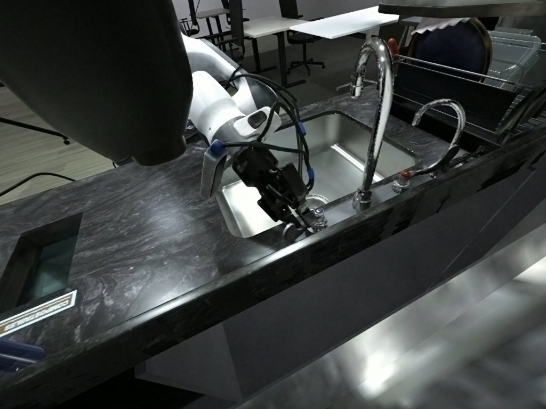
Input: Depth to the faucet handle located at (292, 230), please.
Output: The camera is 35.9 centimeters from the faucet handle located at (292, 230).
Input: Which is nearer to us in this shot, the spot at pixel (138, 190) or the spot at pixel (291, 142)?
Output: It's the spot at pixel (138, 190).
Input: Report the depth value at the spot at pixel (276, 271).
Output: 37.0 centimeters, roughly.
Input: distance the spot at pixel (298, 224) and the spot at pixel (276, 271)
Output: It's about 10.1 centimeters.
